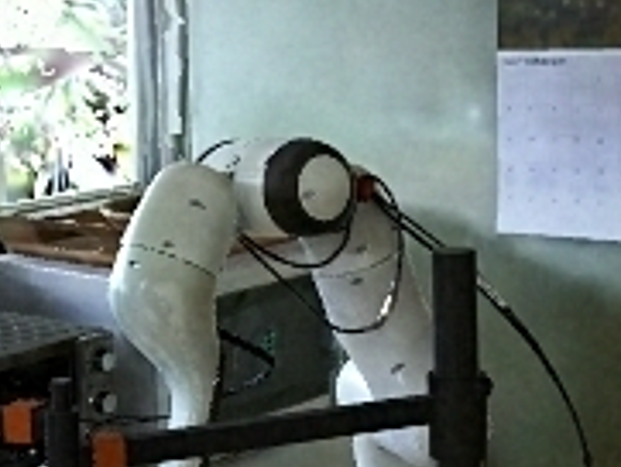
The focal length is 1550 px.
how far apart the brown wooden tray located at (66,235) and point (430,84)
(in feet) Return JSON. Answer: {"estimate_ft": 2.2}
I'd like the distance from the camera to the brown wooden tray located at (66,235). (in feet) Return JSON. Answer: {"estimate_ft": 8.5}
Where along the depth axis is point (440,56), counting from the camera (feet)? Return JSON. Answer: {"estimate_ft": 8.6}
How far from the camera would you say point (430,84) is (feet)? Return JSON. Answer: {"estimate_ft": 8.7}
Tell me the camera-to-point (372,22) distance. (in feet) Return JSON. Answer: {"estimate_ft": 8.9}
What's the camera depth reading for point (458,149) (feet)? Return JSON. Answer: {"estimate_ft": 8.7}
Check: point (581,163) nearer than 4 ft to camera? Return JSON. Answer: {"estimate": false}
